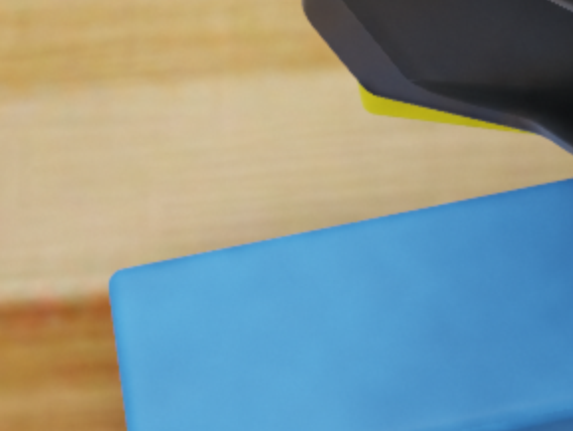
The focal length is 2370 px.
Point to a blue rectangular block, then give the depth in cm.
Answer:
(496,312), 26.5 cm

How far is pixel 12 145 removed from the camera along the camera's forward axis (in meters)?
0.318

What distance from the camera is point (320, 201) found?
30.7 cm

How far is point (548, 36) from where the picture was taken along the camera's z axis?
7.55 inches

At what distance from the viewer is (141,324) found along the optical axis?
0.270 metres

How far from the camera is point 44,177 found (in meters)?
0.315

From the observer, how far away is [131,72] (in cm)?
32.2

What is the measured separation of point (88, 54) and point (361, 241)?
6.8cm

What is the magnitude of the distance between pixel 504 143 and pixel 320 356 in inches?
2.18

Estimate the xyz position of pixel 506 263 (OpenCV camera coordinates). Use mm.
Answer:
(25, 5, 268)

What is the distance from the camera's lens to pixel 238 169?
31.1 cm

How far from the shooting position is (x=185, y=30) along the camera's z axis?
324 millimetres

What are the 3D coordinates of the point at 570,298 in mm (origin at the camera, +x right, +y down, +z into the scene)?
(31, 9, 264)
